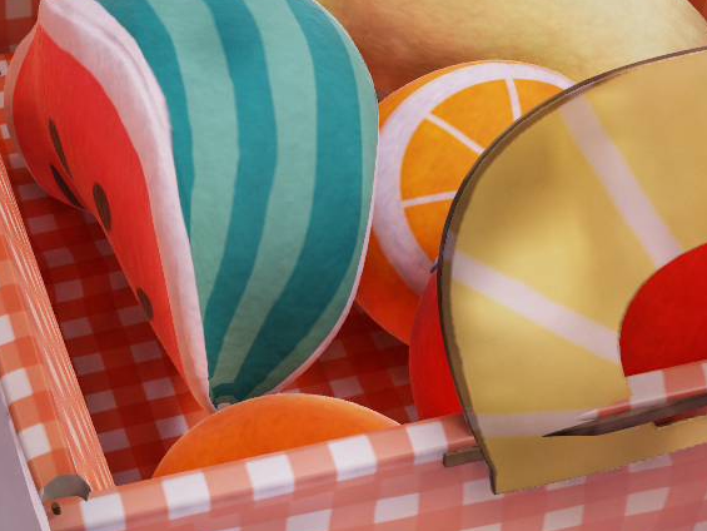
> Depth to the watermelon slice toy at (149, 65), please.
1: 68.1 cm
2: 122.3 cm
3: 38.0 cm
3
> Looking at this photo, what's the depth of point (533, 19)?
1: 63.8 cm
2: 44.5 cm
2
> How big is the depth gap between point (352, 276) and point (559, 529)?
1: 3.1 cm
2: 1.7 cm
3: 5.5 cm
3
> Depth reading at point (302, 147)?
1: 81.3 cm
2: 7.7 cm
3: 16.9 cm
4: 37.0 cm
4
> Estimate the camera's range to point (157, 317).
1: 38.0 cm
2: 22.0 cm
1
> what depth is point (534, 350) at
1: 29.2 cm
2: 14.3 cm
1
